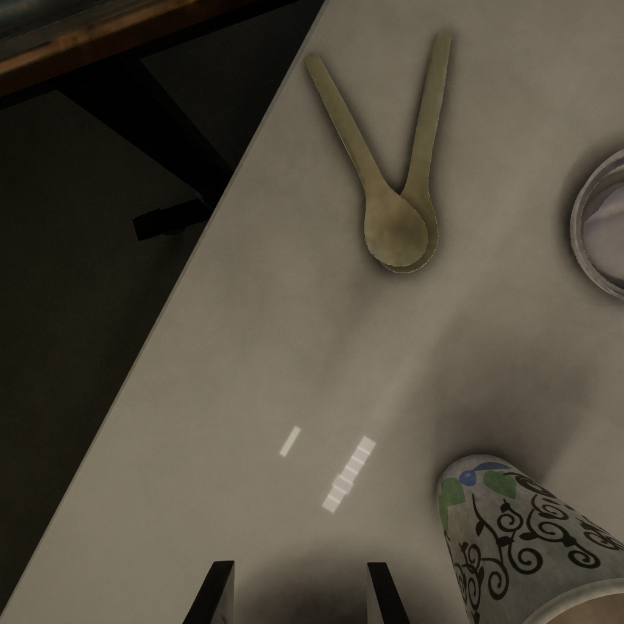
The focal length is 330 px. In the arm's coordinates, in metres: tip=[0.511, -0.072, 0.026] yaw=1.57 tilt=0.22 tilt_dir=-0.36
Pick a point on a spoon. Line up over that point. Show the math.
Spoon: pixel (403, 244)
Where the gripper would land: (318, 446)
Gap right in the image ≈ 0.053 m
Gap up in the image ≈ 0.132 m
Image right, in the arm's axes = (cos(yaw), sin(yaw)) = (cos(1.57), sin(1.57)) = (0.001, 1.000)
Image up, in the arm's axes = (-sin(yaw), cos(yaw)) = (-1.000, 0.001)
Move = gap right · image right + gap up · image up = 0.053 · (0.001, 1.000) + 0.132 · (-1.000, 0.001) = (-0.132, 0.053) m
Goal = tip + move = (0.511, -0.072) + (-0.132, 0.053) = (0.379, -0.019) m
Distance to move = √((-0.132)² + 0.053²) = 0.142 m
Lined up before the move (within 0.02 m)? 0.142 ≥ 0.02, so no
